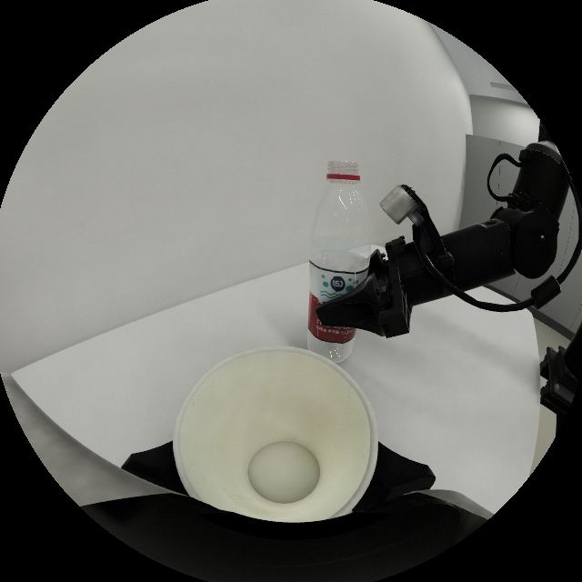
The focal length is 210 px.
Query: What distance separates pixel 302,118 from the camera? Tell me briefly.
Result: I'd estimate 386 millimetres.
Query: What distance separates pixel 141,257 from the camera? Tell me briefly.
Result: I'd estimate 319 millimetres.
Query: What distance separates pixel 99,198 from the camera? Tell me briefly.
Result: I'd estimate 226 millimetres.
